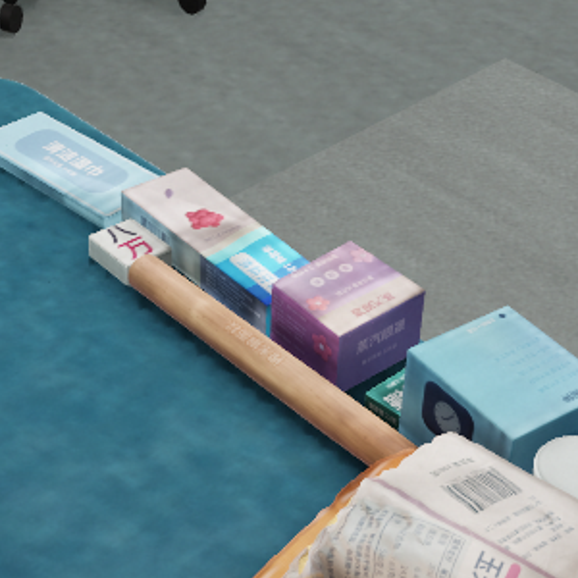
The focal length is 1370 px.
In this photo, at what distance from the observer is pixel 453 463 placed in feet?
2.180

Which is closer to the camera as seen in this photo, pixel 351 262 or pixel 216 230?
pixel 351 262

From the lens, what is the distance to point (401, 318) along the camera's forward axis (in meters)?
0.822

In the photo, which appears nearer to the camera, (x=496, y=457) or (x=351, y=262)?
(x=496, y=457)

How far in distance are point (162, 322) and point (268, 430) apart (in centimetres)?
11.7

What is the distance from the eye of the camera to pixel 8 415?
2.617ft

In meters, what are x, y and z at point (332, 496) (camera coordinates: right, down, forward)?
(0.024, 0.114, 0.754)

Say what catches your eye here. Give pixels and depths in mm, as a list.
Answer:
- brown wooden rolling pin (299,388): 791 mm
- small white block (124,236): 911 mm
- pale blue flat pack (45,162): 986 mm

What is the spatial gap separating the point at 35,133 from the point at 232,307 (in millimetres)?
239

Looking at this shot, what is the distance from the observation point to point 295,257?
2.886ft

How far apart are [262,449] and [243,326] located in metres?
0.085

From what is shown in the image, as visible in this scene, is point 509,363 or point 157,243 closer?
point 509,363

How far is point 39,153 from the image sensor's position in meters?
0.996

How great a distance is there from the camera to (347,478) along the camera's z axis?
0.765 m

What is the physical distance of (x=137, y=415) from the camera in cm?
80.1

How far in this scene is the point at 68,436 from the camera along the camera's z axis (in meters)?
0.785

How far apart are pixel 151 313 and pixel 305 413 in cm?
14.1

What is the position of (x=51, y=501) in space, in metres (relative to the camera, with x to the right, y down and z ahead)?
(-0.129, 0.115, 0.745)
